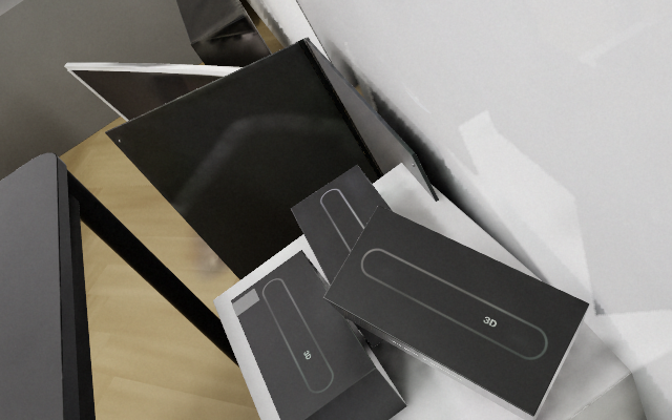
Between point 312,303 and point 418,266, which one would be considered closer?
point 418,266

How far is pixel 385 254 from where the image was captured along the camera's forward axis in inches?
22.43

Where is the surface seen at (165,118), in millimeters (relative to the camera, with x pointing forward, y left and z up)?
(1210, 325, 175)

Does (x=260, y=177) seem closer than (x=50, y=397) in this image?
No

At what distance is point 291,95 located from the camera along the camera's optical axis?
117.7 centimetres

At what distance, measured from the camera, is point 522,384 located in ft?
1.63

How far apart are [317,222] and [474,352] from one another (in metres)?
0.29

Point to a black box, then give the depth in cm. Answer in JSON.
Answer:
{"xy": [505, 349], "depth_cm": 51.1}

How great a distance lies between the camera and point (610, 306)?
48.5 centimetres

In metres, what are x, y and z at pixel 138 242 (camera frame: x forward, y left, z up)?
(1.027, 0.320, -0.052)

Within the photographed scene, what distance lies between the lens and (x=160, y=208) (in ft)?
7.24

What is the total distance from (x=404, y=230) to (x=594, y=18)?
1.095ft

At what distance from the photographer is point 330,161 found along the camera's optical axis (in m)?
1.28

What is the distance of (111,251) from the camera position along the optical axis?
2.16 meters

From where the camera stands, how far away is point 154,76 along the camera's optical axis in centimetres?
169.3

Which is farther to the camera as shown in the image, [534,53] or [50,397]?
[50,397]

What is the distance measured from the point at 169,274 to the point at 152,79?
82.1 cm

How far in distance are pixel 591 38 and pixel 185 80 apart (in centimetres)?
145.6
